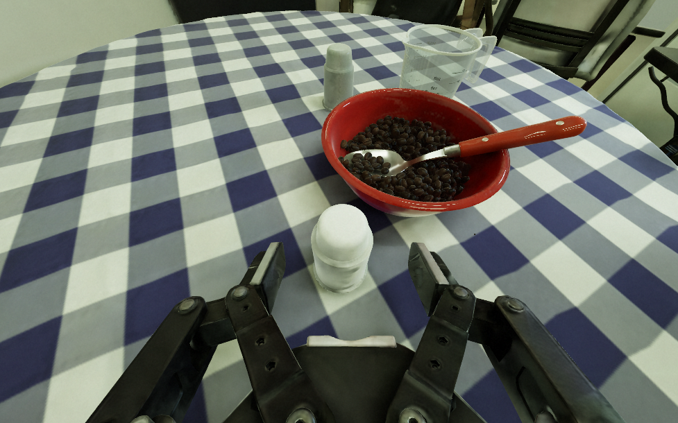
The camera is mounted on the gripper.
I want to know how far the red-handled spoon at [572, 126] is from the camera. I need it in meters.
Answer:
about 0.164 m
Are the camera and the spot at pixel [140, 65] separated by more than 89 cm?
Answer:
no
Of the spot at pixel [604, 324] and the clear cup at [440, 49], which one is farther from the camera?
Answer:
the clear cup at [440, 49]
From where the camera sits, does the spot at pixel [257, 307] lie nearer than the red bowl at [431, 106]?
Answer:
yes
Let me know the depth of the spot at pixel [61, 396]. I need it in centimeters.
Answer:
about 13.8 cm
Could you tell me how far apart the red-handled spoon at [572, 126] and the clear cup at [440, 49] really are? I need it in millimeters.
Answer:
about 195 mm
